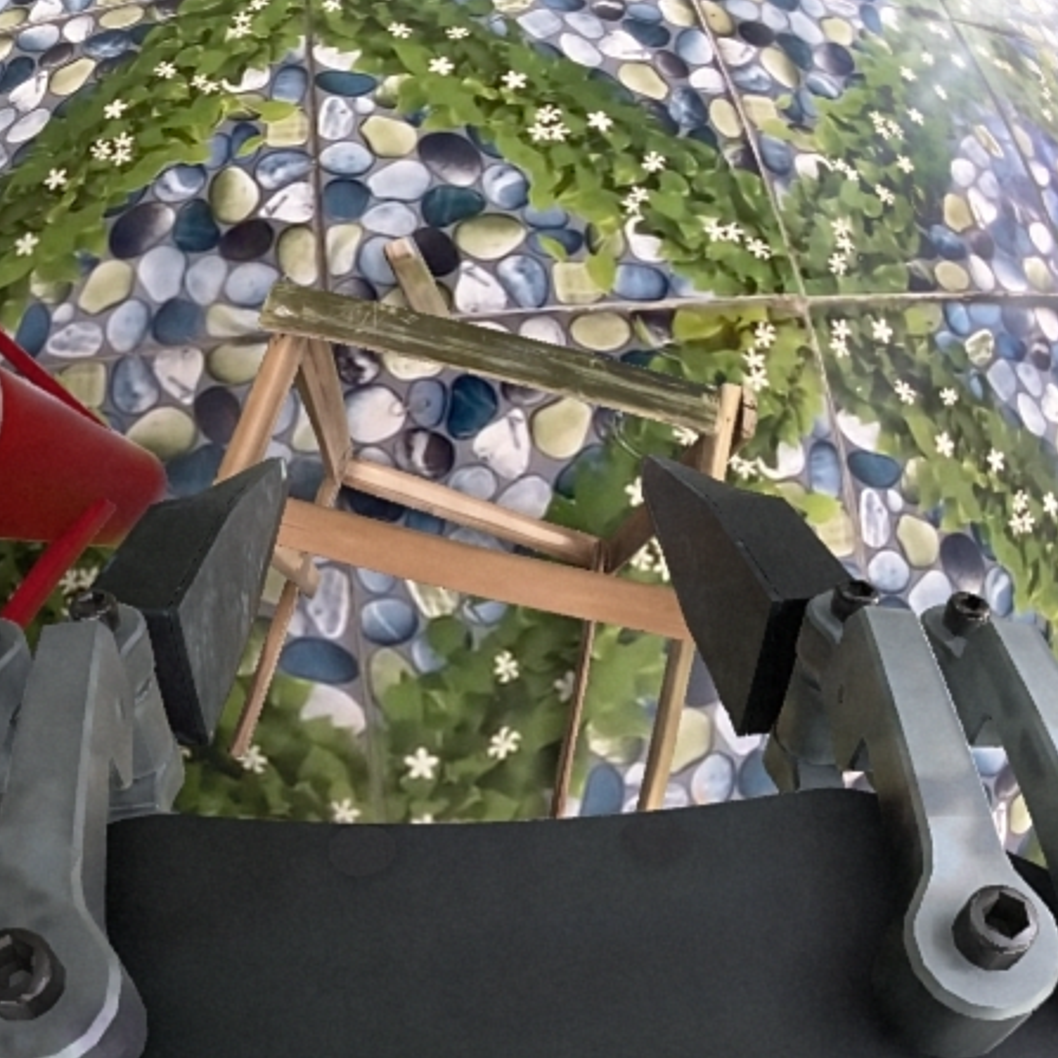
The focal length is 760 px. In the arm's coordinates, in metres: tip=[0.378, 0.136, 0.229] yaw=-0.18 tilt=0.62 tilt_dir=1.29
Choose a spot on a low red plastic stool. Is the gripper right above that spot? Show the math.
Low red plastic stool: at (100, 484)
Going straight down, the gripper lands at: (426, 552)
Gap right in the image ~ -0.196 m
Gap up in the image ~ 0.055 m
Image right, in the arm's axes = (cos(yaw), sin(yaw)) = (cos(-0.18), sin(-0.18)) = (0.984, -0.179)
Image up, in the arm's axes = (-sin(yaw), cos(yaw)) = (0.179, 0.984)
Move = gap right * image right + gap up * image up = -0.196 * (0.984, -0.179) + 0.055 * (0.179, 0.984) = (-0.183, 0.089) m
Goal = tip + move = (0.378, 0.136) + (-0.183, 0.089) = (0.195, 0.225) m
Length of the move = sqrt((-0.183)**2 + 0.089**2) = 0.203 m
Lined up (within 0.02 m)? 0.203 >= 0.02, so no
